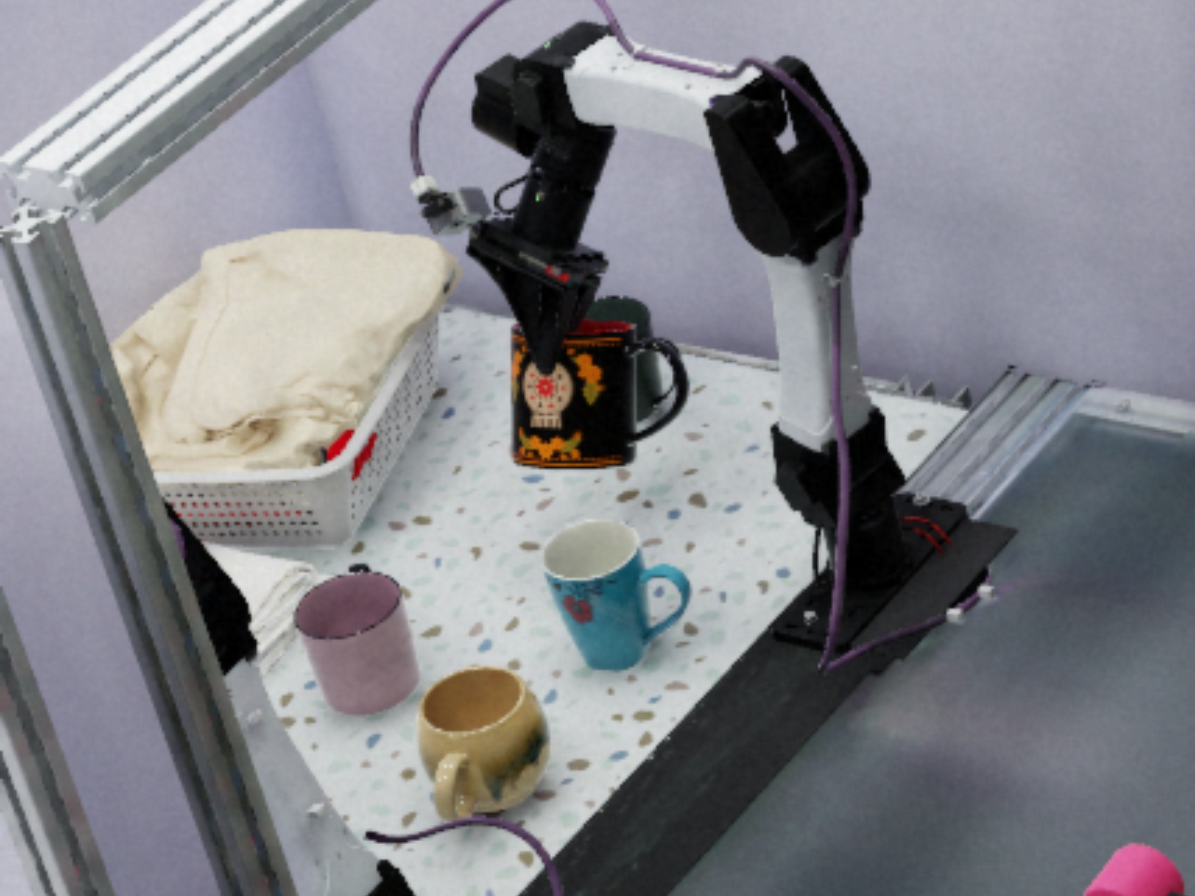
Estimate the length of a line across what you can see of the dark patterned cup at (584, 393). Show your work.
Real size ≈ 14.8 cm
Endpoints: (511, 393), (689, 393)
Size in the image = 689 - 511 = 178 px
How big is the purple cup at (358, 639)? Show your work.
Real size ≈ 11.9 cm
Endpoints: (337, 575), (382, 711)
Size in the image = √((382 - 337)² + (711 - 575)²) = 143 px
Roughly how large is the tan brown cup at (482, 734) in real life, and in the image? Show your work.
Real size ≈ 11.5 cm
Endpoints: (467, 667), (499, 808)
Size in the image = √((499 - 467)² + (808 - 667)²) = 145 px
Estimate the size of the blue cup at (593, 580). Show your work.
Real size ≈ 11.6 cm
Endpoints: (550, 539), (656, 639)
Size in the image = √((656 - 550)² + (639 - 539)²) = 146 px
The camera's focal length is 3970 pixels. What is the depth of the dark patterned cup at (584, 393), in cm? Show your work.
Distance from the camera = focal length × real size / size in the image = 3970 × 14.8 / 178 = 330.1 cm
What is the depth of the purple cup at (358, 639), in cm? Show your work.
Distance from the camera = focal length × real size / size in the image = 3970 × 11.9 / 143 = 330.4 cm
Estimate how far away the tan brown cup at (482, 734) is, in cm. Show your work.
Distance from the camera = focal length × real size / size in the image = 3970 × 11.5 / 145 = 314.9 cm
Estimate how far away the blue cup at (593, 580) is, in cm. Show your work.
Distance from the camera = focal length × real size / size in the image = 3970 × 11.6 / 146 = 315.4 cm
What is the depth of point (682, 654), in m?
3.195
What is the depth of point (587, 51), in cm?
311.9
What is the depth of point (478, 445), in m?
3.523
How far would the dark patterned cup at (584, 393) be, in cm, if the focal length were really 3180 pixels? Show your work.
Distance from the camera = focal length × real size / size in the image = 3180 × 14.8 / 178 = 264.4 cm
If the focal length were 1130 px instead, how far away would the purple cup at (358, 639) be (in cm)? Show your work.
Distance from the camera = focal length × real size / size in the image = 1130 × 11.9 / 143 = 94.0 cm
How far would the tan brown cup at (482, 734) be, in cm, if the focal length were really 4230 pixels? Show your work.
Distance from the camera = focal length × real size / size in the image = 4230 × 11.5 / 145 = 335.5 cm
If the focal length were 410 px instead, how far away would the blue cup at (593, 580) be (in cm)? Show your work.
Distance from the camera = focal length × real size / size in the image = 410 × 11.6 / 146 = 32.6 cm
